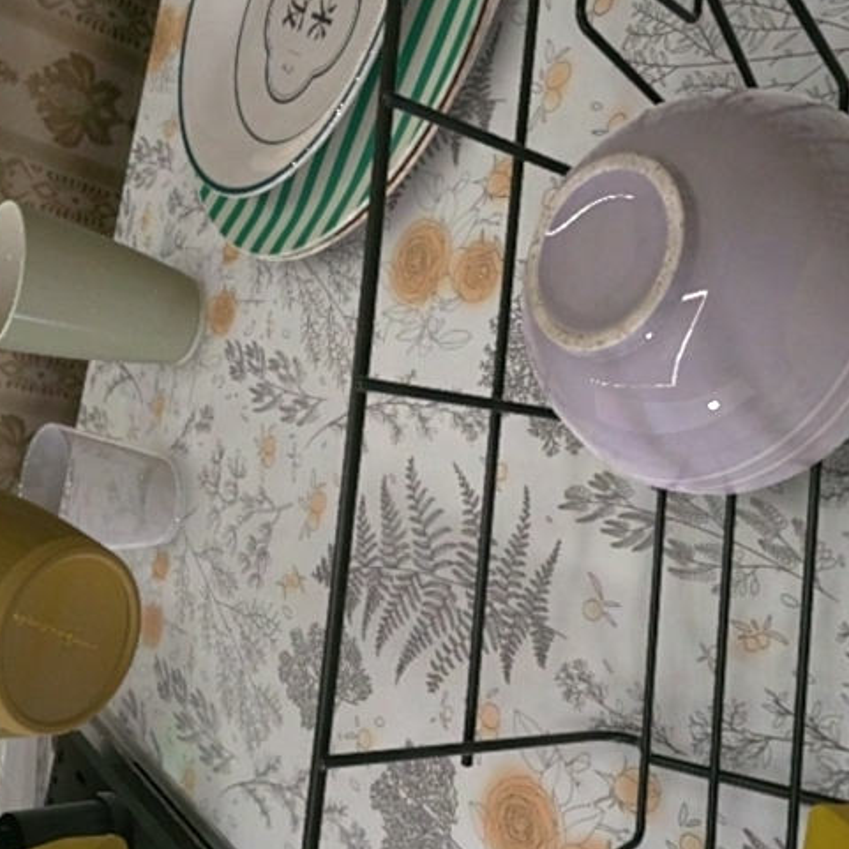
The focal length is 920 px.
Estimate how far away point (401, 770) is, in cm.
41.1
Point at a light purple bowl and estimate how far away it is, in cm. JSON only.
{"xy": [715, 244], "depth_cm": 22.0}
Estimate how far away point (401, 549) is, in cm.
42.3
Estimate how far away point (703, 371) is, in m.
0.228
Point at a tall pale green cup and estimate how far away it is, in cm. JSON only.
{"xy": [20, 286], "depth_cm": 48.5}
